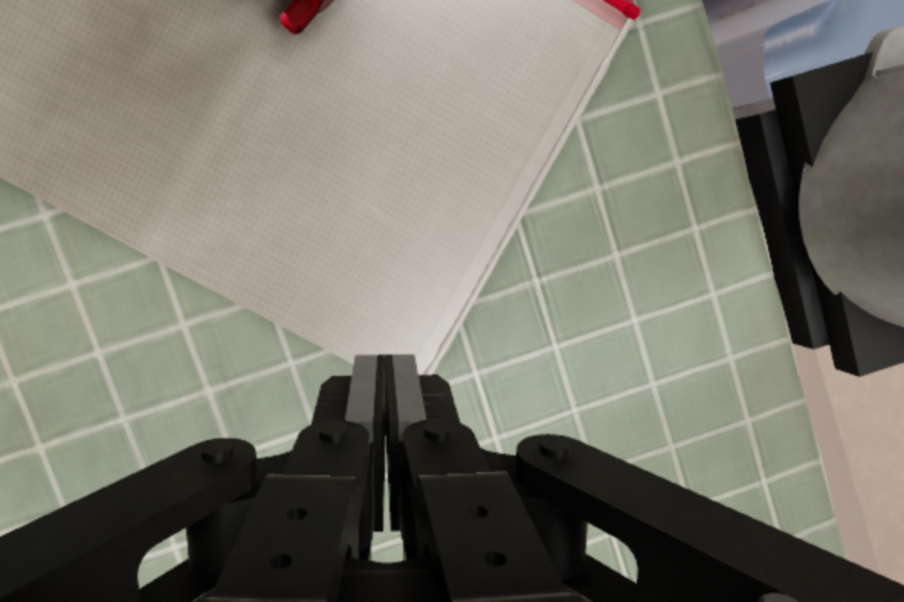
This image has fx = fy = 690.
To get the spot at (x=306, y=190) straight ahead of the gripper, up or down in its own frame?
Up

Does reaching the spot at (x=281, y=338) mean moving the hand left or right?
Left

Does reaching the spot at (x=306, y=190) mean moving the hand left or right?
Left

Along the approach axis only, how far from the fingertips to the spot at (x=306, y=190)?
~22.2 cm

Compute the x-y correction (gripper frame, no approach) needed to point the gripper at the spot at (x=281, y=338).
Left by 5.5 cm and down by 5.8 cm

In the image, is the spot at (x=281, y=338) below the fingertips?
No

